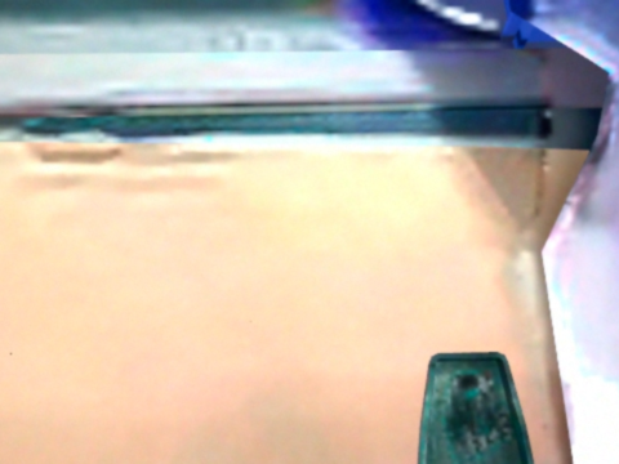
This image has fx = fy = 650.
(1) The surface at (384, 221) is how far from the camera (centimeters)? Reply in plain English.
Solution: The picture puts the surface at (384, 221) at a depth of 27.3 centimetres.
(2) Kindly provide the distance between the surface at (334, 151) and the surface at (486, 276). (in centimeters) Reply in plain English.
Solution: The direct distance between the surface at (334, 151) and the surface at (486, 276) works out to 8.2 centimetres.
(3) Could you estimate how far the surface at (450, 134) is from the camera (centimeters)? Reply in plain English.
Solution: In camera coordinates, the surface at (450, 134) has a depth of 29.1 centimetres.
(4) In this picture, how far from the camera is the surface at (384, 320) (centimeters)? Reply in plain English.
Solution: The surface at (384, 320) is at a depth of 26.1 centimetres.
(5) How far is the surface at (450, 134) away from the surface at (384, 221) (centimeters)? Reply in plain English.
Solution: The surface at (450, 134) and the surface at (384, 221) sit about 5.3 centimetres from each other.
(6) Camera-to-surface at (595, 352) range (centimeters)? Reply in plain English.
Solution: The camera is separated from the surface at (595, 352) by 25.5 centimetres.
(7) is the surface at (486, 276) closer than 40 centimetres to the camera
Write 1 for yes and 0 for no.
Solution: 1
